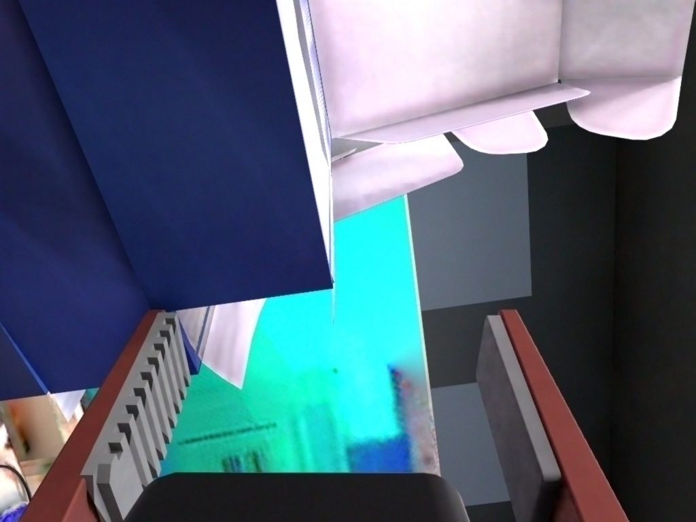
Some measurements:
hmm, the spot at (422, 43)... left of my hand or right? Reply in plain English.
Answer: From what I can see, right.
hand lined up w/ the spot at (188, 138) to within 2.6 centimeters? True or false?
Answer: False.
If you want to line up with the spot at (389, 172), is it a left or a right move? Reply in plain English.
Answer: Right, judging by the image.
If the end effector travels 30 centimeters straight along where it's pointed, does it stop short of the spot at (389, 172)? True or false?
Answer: False.
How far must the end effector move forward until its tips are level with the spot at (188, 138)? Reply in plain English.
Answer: Roughly 0.6 centimeters.
